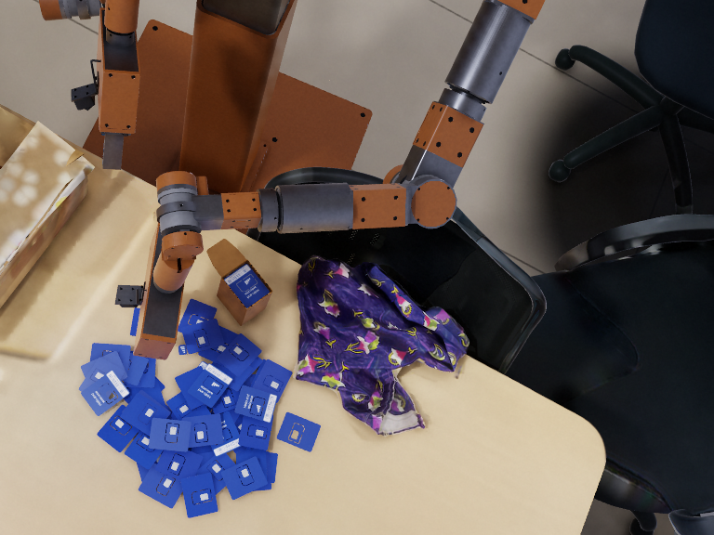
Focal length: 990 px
Operator: How far away from the viewer does the spot at (199, 68) sit in feet?
Robot: Approximately 5.7 ft
Operator: From the spot at (416, 280), how far is the purple floral cloth seen at (347, 358) in feet?
Robot: Approximately 0.6 ft
Operator: delta depth the spot at (168, 28) vs the purple floral cloth seen at (347, 358) in feet?
Robot: Approximately 2.6 ft
Operator: Which of the spot at (416, 280) and the spot at (432, 111) is at the front, depth-wise?
Robot: The spot at (432, 111)
